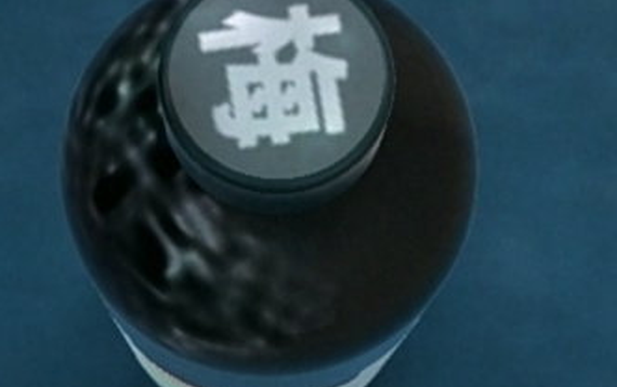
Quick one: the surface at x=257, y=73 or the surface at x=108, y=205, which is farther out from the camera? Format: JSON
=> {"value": "surface at x=108, y=205"}
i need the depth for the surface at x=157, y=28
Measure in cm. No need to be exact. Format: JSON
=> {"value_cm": 24}
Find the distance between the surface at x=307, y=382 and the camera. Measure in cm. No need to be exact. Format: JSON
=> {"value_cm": 27}
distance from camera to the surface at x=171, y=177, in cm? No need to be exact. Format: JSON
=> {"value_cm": 23}
